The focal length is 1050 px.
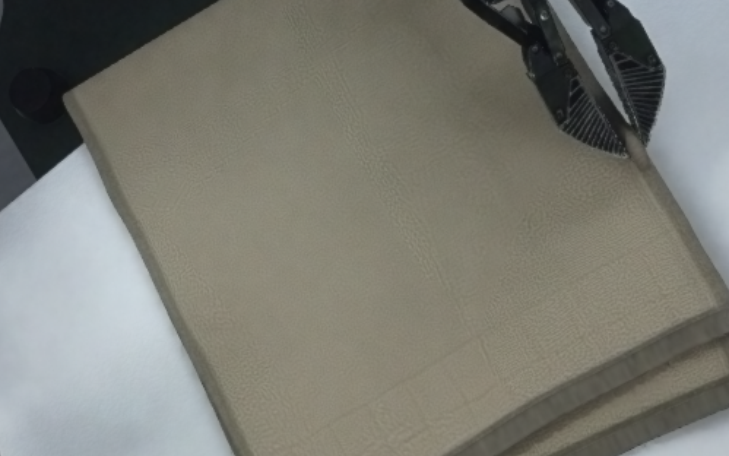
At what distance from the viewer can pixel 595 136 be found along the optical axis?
2.062ft

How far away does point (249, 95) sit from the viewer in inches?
29.57

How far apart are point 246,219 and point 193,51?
12.9 centimetres

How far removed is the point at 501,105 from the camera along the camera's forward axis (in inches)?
27.50

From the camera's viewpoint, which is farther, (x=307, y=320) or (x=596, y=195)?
(x=307, y=320)

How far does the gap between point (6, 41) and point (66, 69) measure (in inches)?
3.75

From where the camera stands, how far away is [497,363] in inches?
26.83

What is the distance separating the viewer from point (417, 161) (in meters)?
0.713

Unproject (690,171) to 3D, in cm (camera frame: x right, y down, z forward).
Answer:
(21.2, -3.7, 68.0)

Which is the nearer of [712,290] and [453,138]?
[712,290]

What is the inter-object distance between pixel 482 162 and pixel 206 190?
197mm

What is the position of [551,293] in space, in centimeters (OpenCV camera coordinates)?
(12.1, 4.2, 67.9)

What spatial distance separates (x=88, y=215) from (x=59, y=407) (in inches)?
5.46

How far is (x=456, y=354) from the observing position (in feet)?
2.260

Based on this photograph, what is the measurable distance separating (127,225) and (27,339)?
11.4cm

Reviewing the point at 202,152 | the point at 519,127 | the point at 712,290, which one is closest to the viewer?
the point at 712,290

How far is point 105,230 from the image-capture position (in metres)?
0.772

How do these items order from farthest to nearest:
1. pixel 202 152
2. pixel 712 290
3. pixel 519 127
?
pixel 202 152 > pixel 519 127 > pixel 712 290

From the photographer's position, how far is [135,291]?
2.491 feet

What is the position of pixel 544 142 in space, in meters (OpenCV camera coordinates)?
(0.117, -0.056, 0.683)

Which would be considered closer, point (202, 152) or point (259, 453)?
point (259, 453)

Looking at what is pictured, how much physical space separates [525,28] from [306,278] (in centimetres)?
22.7

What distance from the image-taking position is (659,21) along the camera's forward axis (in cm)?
69.9
